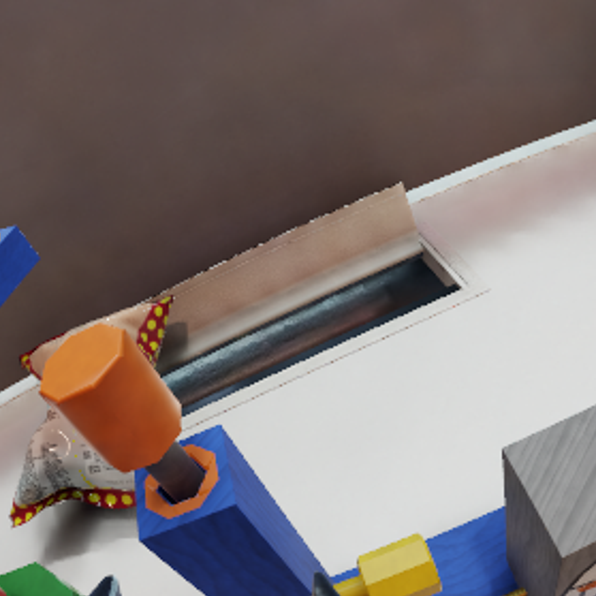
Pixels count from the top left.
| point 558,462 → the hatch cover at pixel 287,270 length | 349 millimetres |
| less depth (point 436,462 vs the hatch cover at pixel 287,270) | Point 436,462 |
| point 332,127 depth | 491 millimetres |
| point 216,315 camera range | 514 millimetres |
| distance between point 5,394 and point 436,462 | 466 millimetres |
